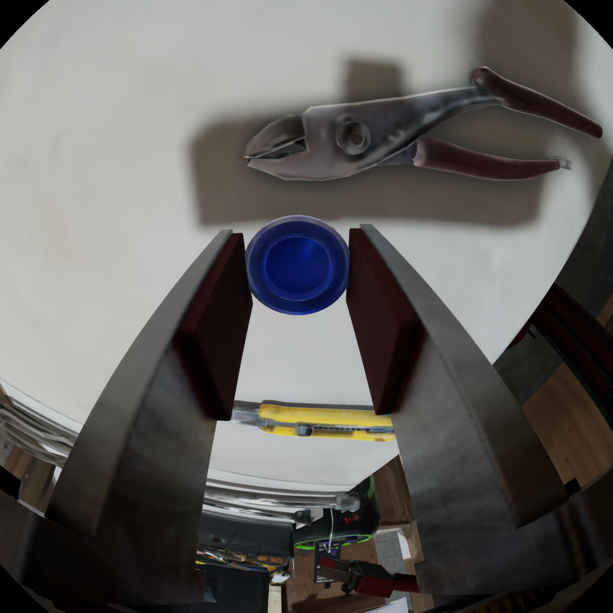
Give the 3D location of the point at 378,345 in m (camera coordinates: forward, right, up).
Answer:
(0.048, 0.013, -0.007)

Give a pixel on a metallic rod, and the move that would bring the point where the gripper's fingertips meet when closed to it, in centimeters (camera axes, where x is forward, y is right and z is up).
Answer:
[313,514], offset (30.9, 1.5, -37.2)

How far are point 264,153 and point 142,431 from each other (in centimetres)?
11.7

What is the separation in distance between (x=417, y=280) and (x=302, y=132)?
0.093 m

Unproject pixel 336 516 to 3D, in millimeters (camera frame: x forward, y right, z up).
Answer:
(536, 73, -516)

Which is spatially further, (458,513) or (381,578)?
(381,578)

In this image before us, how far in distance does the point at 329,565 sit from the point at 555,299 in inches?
36.40

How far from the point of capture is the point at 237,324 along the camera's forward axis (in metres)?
0.061

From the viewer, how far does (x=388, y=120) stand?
10.1 centimetres

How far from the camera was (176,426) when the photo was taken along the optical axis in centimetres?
3.2

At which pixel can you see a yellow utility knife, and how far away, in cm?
(283,417), 21.0 cm

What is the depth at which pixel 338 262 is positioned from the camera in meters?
0.076

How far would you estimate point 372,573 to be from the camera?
0.367 metres

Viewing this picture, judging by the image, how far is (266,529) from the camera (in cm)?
46.7

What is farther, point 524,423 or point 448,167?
point 448,167

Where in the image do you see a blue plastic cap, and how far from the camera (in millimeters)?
(315,278), 79 millimeters

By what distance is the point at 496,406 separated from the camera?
2.3cm

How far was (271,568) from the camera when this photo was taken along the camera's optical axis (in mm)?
530

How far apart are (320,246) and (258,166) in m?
0.066

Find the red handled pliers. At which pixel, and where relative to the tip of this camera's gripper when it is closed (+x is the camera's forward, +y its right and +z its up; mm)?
(386, 138), offset (29, 39, 66)

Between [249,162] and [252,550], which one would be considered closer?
[249,162]
